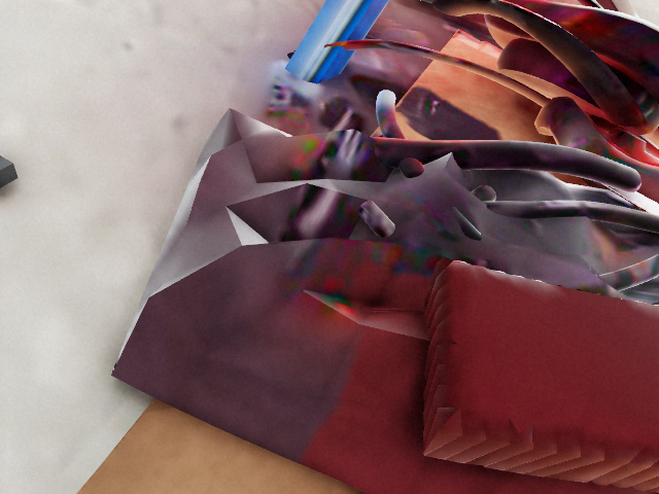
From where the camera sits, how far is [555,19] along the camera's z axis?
304 millimetres

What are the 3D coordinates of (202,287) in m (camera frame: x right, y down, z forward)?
(-0.045, 0.014, 0.169)

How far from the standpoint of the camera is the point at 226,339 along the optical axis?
0.17 metres

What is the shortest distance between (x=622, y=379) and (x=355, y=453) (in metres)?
0.09

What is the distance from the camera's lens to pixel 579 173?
26.2 centimetres

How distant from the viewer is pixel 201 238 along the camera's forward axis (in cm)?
19.1

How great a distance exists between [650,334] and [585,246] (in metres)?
0.09

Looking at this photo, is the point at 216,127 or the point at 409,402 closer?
the point at 409,402

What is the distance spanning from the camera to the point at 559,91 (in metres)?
0.35

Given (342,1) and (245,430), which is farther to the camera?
(342,1)

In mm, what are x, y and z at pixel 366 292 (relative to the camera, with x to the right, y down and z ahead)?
(15, 19, 199)

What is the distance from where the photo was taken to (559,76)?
1.072ft

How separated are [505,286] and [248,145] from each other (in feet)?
0.47

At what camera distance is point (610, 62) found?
31.6 cm

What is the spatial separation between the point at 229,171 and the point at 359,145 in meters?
0.07

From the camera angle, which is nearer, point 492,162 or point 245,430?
point 245,430

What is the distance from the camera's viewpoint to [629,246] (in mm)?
255

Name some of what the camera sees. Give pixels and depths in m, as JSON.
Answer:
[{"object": "dark red rectangular block", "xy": [541, 389], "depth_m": 0.137}, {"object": "blue block", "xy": [340, 26], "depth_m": 0.353}]
